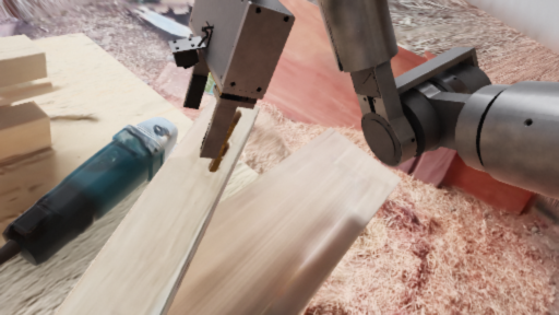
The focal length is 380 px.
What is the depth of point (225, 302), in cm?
41.6
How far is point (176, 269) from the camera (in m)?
0.35
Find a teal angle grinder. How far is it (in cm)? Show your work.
Pixel: (106, 167)
Edge pixels: (18, 254), (173, 122)
Apparent span = √((173 − 18)² + (254 − 122)²) = 204 px
True span ≈ 25.6 cm
Depth = focal length × true span ÷ apparent span = 380 × 25.6 ÷ 204 = 47.7 cm
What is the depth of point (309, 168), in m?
0.64
